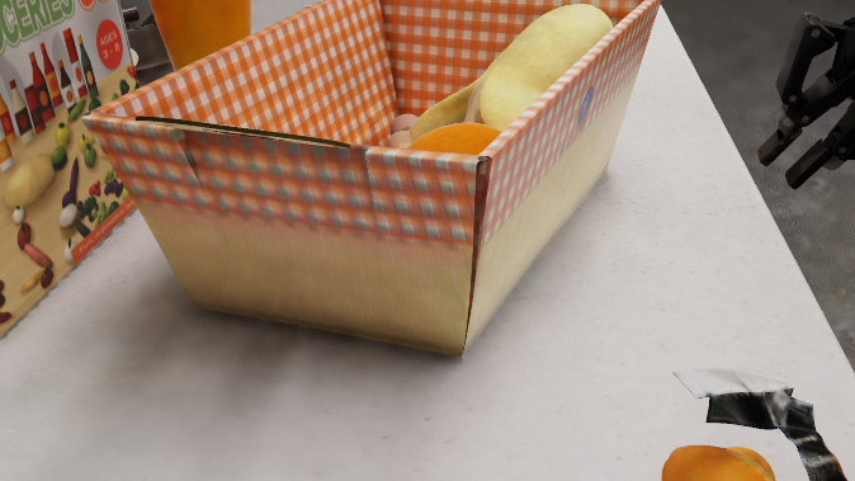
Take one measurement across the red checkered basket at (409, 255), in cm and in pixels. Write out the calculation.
Physical size ≈ 26.2 cm
Edges: (177, 280), (641, 59)
Apparent size = sqrt((641 - 177)^2 + (280 - 59)^2) = 514 px
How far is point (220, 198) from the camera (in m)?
0.44
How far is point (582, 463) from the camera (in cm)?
38.0
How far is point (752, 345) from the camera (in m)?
0.45
